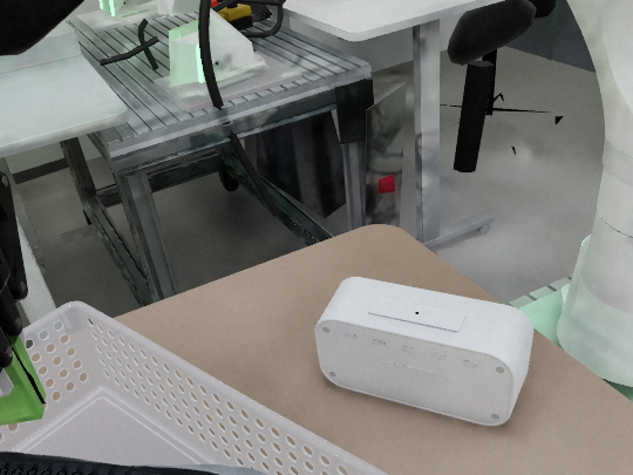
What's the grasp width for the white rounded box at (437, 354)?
3.2 in
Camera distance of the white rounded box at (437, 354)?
16.5 in
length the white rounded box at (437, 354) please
5.4 in
